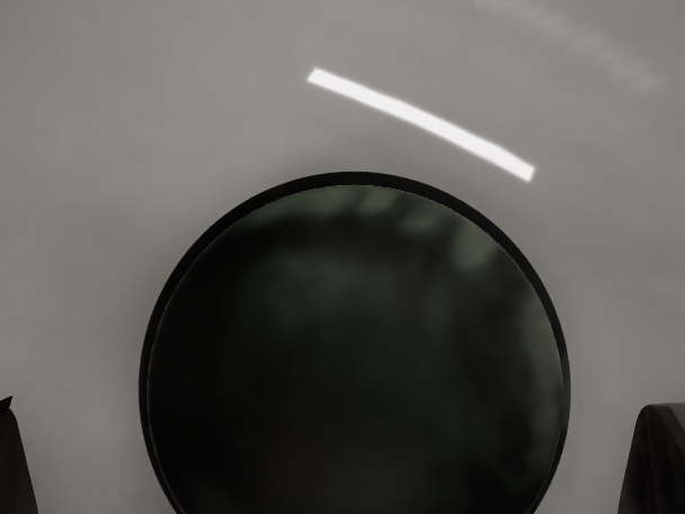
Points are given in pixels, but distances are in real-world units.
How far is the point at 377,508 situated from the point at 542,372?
22mm

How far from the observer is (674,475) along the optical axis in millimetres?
69

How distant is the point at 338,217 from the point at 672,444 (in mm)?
41

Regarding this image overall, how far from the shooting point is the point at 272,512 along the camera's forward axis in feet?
0.231

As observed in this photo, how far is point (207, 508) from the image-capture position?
0.072 m

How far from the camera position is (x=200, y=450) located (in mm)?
72

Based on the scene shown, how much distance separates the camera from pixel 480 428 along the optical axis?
0.071 metres

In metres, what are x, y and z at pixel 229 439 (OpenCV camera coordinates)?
(-0.011, 0.018, 0.071)

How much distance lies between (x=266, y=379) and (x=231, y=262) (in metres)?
0.013

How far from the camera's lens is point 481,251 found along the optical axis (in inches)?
2.98

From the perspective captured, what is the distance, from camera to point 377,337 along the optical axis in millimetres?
71

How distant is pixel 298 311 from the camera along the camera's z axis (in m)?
0.072

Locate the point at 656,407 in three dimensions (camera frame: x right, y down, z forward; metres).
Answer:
(0.033, 0.016, 0.074)

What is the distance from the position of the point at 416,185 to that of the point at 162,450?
0.050 metres

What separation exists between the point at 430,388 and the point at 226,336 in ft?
0.071

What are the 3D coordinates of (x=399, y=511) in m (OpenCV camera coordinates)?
(0.006, 0.025, 0.070)

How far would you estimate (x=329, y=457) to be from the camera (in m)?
0.069
